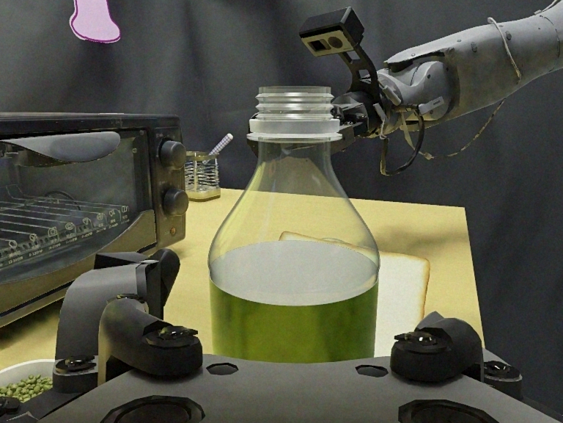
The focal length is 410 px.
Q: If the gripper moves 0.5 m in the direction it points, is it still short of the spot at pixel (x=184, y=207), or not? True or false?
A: False.
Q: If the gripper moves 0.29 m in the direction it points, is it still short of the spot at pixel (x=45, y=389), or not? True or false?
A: False.
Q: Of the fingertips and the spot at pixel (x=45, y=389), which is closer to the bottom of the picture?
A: The spot at pixel (x=45, y=389) is closer to the bottom edge than the fingertips.
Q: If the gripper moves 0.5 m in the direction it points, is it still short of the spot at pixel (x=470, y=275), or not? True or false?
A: False.
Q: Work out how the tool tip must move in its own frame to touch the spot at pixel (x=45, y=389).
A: The fingertips will meet the spot at pixel (x=45, y=389) after a gripper-frame move of 0.173 m to the left, 0.082 m down and 0.136 m forward.
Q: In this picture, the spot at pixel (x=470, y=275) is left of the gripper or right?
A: For the spot at pixel (x=470, y=275), it's right.
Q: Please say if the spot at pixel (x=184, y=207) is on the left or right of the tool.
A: Hmm, left.
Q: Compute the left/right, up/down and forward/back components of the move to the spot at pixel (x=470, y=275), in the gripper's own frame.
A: The fingertips will meet the spot at pixel (x=470, y=275) after a gripper-frame move of 0.236 m to the right, 0.038 m down and 0.366 m forward.
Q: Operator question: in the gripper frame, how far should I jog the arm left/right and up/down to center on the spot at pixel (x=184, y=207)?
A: Move 0.137 m to the left and 0.048 m up.
